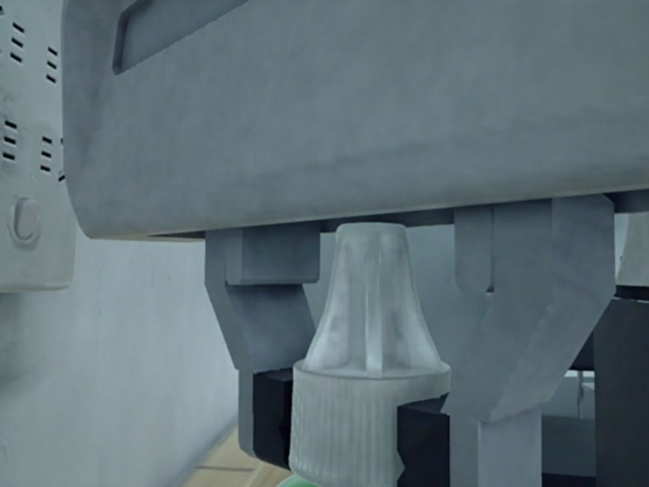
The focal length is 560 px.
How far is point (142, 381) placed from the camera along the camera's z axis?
44.1 cm

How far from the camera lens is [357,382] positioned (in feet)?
0.279

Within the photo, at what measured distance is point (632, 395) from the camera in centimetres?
46.6

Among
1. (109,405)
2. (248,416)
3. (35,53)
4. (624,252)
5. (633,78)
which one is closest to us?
(633,78)

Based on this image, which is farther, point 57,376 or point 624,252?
point 624,252

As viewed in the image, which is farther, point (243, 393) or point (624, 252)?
point (624, 252)

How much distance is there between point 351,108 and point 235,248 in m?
0.045

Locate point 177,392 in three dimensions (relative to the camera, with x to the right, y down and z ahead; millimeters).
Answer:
(-132, 135, 515)

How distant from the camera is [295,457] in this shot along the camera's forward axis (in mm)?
92

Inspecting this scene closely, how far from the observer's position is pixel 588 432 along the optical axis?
131.8 centimetres

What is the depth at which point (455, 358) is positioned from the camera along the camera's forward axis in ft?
3.320

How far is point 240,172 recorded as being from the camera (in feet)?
0.322

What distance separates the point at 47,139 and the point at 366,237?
22.5 centimetres

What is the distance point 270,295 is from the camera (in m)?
0.121

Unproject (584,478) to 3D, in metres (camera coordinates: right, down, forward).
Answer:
(0.498, 0.449, 1.037)

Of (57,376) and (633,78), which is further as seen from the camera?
(57,376)

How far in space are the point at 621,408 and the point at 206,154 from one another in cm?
50.8

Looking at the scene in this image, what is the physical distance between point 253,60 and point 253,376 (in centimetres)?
5.9

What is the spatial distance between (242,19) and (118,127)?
0.052 metres

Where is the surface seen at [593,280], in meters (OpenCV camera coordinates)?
(0.036, 0.005, 0.073)

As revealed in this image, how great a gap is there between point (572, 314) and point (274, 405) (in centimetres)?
5.7

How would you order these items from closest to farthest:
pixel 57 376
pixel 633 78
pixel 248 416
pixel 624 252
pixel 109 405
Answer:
pixel 633 78, pixel 248 416, pixel 57 376, pixel 109 405, pixel 624 252

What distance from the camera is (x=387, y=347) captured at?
93mm
